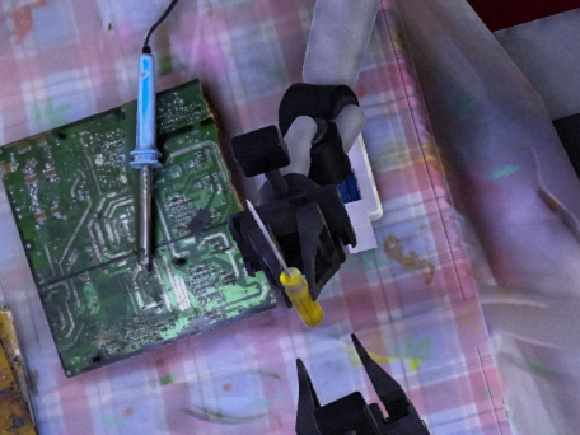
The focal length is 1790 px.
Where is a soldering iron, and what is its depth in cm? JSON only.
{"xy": [146, 107], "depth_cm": 178.9}
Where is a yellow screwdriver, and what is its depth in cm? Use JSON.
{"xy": [296, 293], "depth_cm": 149.6}
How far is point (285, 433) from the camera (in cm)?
177.1
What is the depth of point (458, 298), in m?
1.790
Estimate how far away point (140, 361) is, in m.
1.795
